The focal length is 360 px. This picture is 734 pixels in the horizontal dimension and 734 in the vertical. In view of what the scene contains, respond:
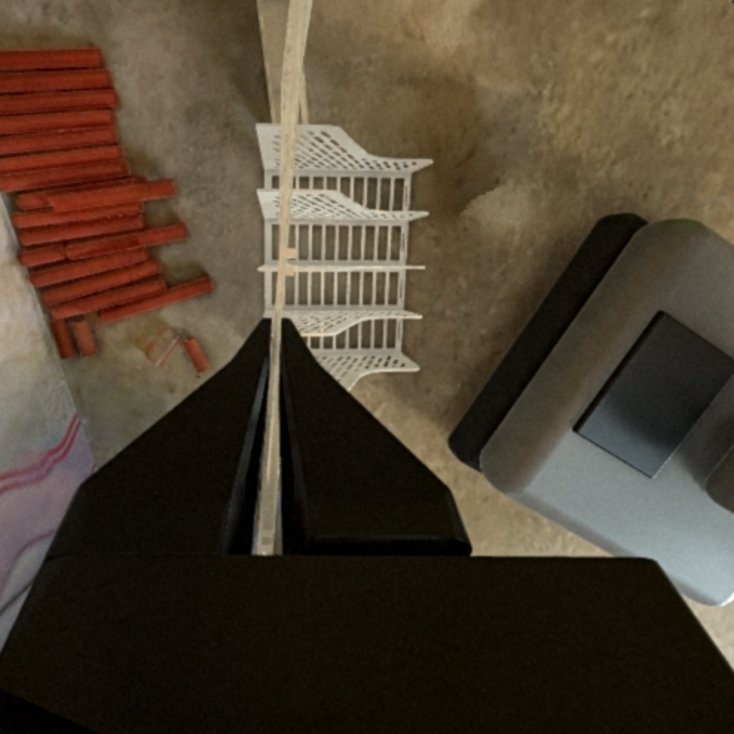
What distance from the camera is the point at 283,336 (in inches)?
3.64

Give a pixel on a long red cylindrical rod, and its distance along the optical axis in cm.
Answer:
(187, 288), 54.6 cm

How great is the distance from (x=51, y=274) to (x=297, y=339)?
2.171 ft

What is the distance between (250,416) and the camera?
0.192ft

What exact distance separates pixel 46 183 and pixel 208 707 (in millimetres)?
727

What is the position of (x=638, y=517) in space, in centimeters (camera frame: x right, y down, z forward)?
(36.8, 19.8, 67.5)

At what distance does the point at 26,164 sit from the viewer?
0.410 m

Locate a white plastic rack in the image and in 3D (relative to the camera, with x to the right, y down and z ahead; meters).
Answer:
[354, 171], at (-0.034, -0.347, 0.569)

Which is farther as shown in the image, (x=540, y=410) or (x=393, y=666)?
(x=540, y=410)

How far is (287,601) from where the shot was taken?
0.040 metres

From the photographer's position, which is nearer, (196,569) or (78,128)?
(196,569)

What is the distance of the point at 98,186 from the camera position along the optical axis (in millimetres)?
453

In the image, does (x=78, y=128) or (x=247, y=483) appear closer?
(x=247, y=483)

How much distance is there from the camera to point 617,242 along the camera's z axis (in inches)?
24.52

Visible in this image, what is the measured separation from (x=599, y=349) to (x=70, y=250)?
0.824 m

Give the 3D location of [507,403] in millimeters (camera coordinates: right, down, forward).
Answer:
(204, 40, 665)

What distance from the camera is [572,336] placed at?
0.607m

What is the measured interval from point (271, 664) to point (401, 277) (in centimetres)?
66.1

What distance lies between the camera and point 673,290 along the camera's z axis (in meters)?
0.564
